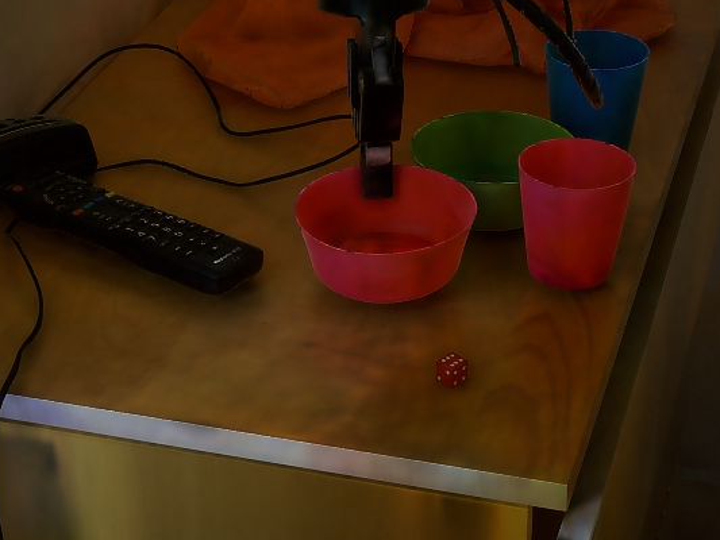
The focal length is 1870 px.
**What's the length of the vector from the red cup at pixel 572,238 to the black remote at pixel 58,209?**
36cm

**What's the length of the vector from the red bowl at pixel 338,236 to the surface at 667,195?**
31cm

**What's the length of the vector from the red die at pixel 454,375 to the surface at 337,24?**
49cm

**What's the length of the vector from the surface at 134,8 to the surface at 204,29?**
14cm

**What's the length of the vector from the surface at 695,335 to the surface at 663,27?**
48cm

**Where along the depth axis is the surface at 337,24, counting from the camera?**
154cm

